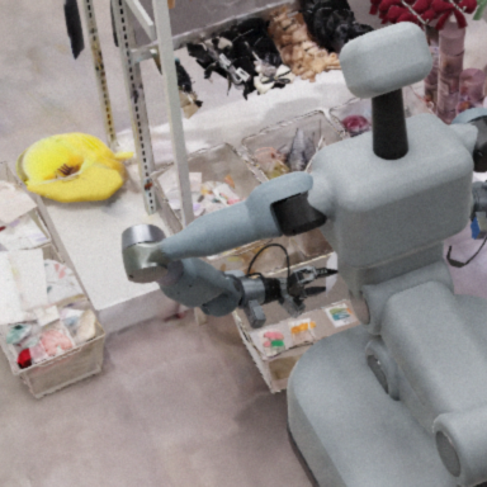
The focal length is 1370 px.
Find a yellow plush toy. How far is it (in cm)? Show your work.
Location: (85, 173)
Edges: (24, 151), (122, 184)
Size in pixels = sqrt((122 - 24)**2 + (184 - 151)**2) = 103 px
Physical size ~ 30.0 cm
Depth = focal length * physical size / size in pixels = 1370 * 30.0 / 103 = 399.0 cm
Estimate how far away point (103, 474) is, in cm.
326.6
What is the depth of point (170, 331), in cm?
355.7
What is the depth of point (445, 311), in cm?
289.7
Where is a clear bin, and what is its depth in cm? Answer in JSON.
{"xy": [3, 169], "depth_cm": 384.4}
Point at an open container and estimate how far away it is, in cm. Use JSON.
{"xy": [43, 381], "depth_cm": 339.5}
